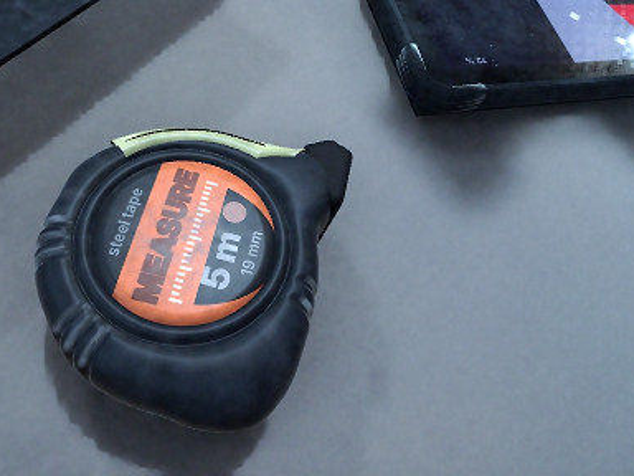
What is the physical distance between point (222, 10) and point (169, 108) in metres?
0.051

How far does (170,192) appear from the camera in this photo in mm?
100

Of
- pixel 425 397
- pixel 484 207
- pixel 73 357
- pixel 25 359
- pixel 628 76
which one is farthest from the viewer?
pixel 628 76

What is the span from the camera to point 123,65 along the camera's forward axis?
0.512 ft

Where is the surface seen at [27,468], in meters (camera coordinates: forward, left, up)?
(0.104, 0.065, -0.052)

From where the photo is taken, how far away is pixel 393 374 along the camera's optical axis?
13.5cm

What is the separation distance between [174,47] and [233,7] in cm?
3.1

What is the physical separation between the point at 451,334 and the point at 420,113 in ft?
0.263

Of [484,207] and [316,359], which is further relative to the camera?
[484,207]

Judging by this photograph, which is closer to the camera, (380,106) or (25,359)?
(25,359)

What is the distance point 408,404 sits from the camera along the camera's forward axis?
0.435ft

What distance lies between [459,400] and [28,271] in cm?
12.2

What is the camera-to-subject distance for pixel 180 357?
0.087 meters

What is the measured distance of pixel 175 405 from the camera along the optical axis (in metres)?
0.087

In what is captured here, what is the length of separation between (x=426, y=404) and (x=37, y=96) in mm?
148

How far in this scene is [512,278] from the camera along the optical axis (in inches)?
6.24

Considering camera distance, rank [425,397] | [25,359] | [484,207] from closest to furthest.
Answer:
1. [25,359]
2. [425,397]
3. [484,207]

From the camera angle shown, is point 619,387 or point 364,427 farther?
point 619,387

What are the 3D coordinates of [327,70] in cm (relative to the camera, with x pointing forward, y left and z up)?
(17.8, -0.4, 6.2)

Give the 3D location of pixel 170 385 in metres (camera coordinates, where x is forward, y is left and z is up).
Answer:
(0.086, 0.027, -0.027)

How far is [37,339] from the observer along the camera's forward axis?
0.378 ft

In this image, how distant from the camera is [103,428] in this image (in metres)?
0.111

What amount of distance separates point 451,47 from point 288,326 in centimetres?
13.3
